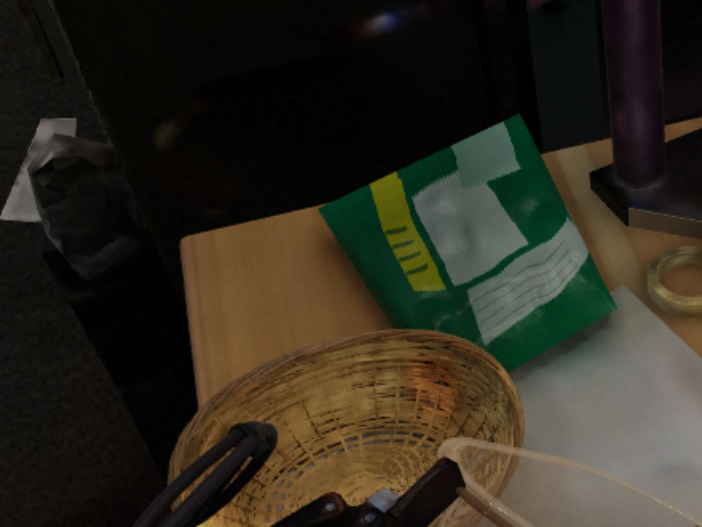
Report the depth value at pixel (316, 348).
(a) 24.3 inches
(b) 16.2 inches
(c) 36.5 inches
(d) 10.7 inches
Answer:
(c)
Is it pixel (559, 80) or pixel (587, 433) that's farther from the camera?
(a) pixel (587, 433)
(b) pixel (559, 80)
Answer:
(b)
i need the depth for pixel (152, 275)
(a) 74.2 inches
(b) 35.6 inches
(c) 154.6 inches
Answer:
(a)
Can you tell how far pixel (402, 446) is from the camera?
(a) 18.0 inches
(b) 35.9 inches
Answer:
(b)
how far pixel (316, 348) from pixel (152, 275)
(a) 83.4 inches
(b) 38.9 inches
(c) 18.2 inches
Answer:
(b)
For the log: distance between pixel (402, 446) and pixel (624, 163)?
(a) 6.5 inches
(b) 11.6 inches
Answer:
(b)
